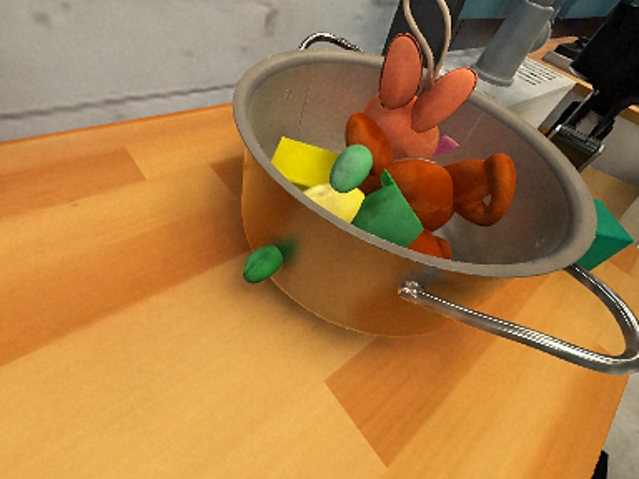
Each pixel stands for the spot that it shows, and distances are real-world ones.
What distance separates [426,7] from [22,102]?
10.35 inches

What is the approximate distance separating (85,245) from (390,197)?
11.7 centimetres

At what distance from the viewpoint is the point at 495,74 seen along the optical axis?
36.5 centimetres

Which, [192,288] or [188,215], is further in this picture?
[188,215]

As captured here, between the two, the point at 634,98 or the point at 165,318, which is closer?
the point at 165,318

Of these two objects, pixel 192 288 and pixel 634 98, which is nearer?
pixel 192 288

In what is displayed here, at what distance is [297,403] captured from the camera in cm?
11.1

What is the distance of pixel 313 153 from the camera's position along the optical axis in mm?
146

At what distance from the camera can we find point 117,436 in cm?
9.2

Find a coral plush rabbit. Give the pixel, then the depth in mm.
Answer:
(411,138), 134 mm

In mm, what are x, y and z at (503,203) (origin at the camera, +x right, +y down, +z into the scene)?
(59, -12, 111)

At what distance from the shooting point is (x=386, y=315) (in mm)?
108

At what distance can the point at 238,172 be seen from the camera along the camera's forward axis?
0.17 metres

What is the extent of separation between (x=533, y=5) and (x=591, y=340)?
32.8 centimetres

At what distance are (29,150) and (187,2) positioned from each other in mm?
106

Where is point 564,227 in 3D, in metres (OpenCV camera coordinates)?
(0.079, -0.005, 0.113)

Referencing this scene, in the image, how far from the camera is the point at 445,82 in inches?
4.57

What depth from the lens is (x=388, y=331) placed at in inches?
4.65
